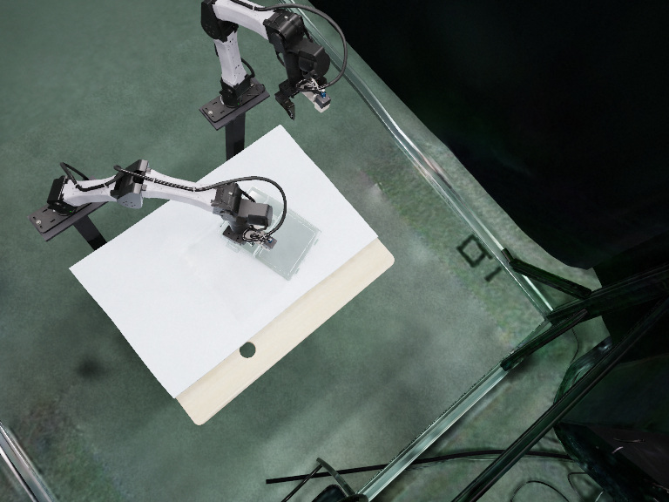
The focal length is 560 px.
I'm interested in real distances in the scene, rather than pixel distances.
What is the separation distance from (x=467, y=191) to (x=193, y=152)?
1276mm

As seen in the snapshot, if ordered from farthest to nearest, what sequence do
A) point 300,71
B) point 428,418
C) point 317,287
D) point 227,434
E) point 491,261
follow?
point 491,261, point 428,418, point 227,434, point 317,287, point 300,71

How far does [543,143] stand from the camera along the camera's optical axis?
210.2 cm

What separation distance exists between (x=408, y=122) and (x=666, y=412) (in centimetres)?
163.2

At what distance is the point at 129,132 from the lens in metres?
2.455

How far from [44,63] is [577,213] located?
235.9 cm

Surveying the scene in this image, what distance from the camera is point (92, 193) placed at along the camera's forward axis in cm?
147.7

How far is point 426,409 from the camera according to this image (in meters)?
2.322

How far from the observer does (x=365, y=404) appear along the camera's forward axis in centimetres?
228.6

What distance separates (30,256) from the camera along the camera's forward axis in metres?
2.234

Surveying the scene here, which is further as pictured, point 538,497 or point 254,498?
point 538,497

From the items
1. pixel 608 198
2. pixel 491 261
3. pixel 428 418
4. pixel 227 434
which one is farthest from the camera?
pixel 491 261

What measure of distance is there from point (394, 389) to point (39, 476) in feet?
4.495

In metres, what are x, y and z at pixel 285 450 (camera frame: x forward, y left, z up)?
(2.184, 0.192, -0.778)

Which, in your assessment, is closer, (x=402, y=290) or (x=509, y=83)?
(x=509, y=83)

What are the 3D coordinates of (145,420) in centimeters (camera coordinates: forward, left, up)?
(213.1, 72.3, -64.6)

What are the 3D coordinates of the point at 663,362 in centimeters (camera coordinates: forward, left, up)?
(205.0, -120.7, -41.1)

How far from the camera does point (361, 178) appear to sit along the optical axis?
2579 millimetres

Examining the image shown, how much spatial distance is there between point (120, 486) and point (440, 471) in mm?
1232

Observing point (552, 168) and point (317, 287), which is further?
point (552, 168)

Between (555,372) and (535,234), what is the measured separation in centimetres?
61.7

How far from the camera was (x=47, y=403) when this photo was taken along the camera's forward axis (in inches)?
82.38

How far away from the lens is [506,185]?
94.11 inches
